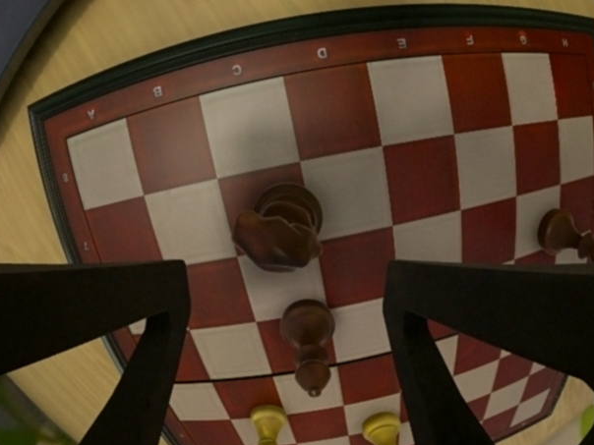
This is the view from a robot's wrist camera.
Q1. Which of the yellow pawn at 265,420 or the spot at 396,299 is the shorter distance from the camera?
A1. the spot at 396,299

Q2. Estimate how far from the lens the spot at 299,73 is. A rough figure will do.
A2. 12 cm

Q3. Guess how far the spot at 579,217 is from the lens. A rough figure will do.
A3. 14 cm

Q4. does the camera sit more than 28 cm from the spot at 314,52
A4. no

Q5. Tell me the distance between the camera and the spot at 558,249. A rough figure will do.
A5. 13 cm

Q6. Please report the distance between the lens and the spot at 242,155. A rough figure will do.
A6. 13 cm

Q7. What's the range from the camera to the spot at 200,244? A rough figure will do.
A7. 14 cm

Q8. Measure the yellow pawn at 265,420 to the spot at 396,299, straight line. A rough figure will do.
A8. 14 cm

